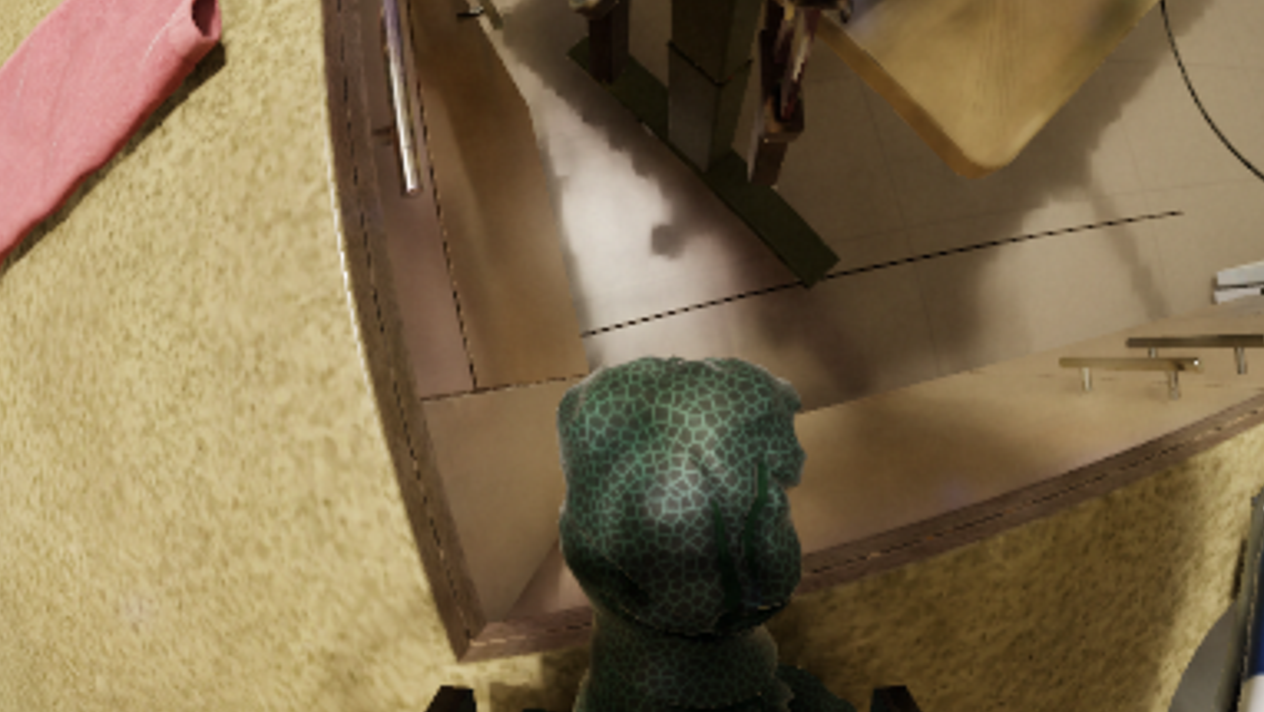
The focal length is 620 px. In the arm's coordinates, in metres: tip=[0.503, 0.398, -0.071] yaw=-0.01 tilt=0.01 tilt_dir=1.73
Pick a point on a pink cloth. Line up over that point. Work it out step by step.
Pink cloth: pixel (47, 104)
Where the gripper would land: (674, 675)
Error right in the picture ≈ -0.319 m
Error up in the picture ≈ 0.223 m
Picture right, in the arm's axes = (cos(yaw), sin(yaw)) = (cos(-0.01), sin(-0.01)) = (1.000, -0.010)
Picture up, in the arm's axes = (-sin(yaw), cos(yaw)) = (0.010, 1.000)
Move = error right × picture right + error up × picture up = -0.319 × (1.000, -0.010) + 0.223 × (0.010, 1.000) = (-0.317, 0.226) m
New position = tip + move = (0.503, 0.398) + (-0.317, 0.226) = (0.186, 0.624) m
Distance to move = √((-0.317)² + 0.226²) = 0.389 m
Lined up before the move (within 0.02 m)? 0.389 ≥ 0.02, so no
